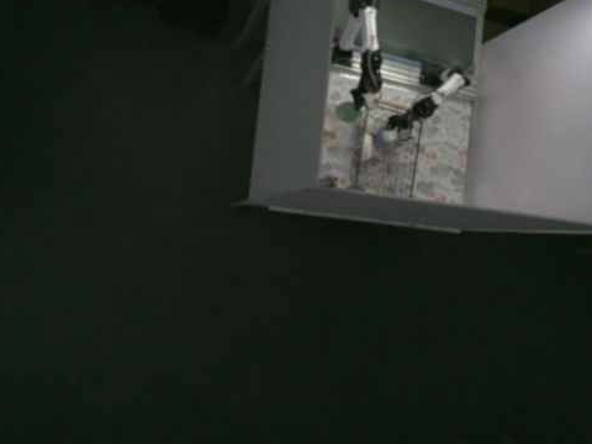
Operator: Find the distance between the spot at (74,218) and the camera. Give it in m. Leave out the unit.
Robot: 2.68
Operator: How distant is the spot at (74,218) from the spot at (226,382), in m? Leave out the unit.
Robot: 1.34
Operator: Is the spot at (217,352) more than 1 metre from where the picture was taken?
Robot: yes
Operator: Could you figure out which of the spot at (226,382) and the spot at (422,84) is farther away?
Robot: spot at (226,382)
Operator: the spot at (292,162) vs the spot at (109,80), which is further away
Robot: spot at (109,80)
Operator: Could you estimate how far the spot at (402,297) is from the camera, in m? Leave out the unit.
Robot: 3.32
